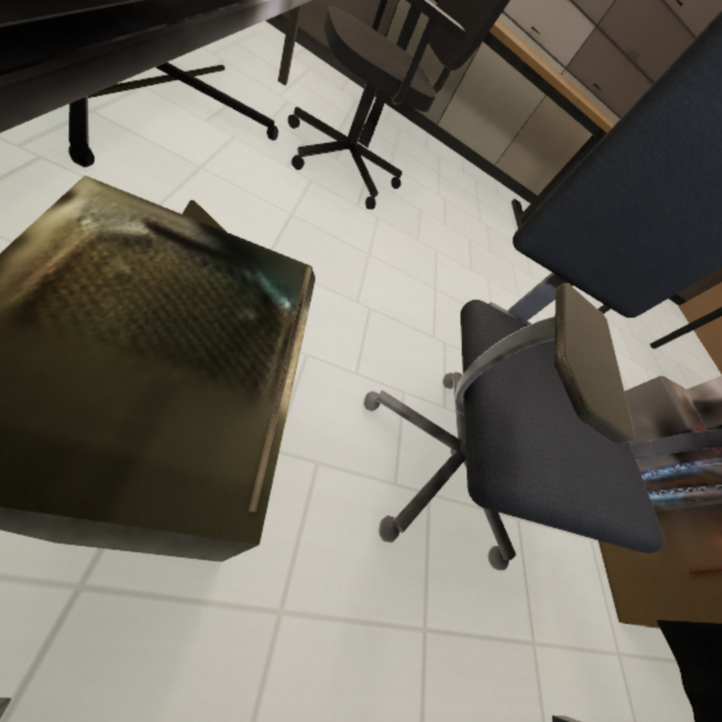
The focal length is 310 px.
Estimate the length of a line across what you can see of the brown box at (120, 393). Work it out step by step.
Physical size: about 39.2 cm
Opposite edges: (88, 547), (160, 205)
Size in the image = sqrt((160 - 88)^2 + (547 - 205)^2) = 349 px
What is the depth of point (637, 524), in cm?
58.9
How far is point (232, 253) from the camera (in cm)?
38.9
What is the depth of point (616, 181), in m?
0.570
